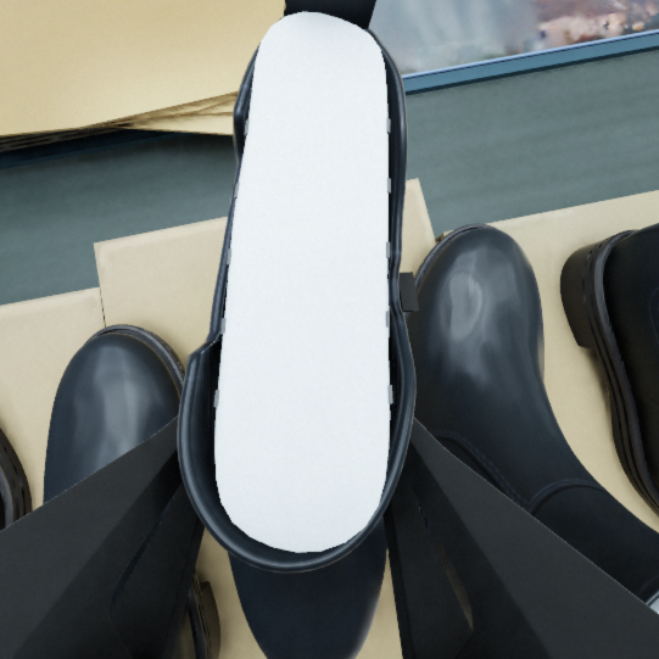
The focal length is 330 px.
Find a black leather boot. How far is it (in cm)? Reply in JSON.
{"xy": [296, 394], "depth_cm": 5.6}
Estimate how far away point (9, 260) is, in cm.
37.7
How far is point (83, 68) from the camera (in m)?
0.314
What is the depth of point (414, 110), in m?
0.409
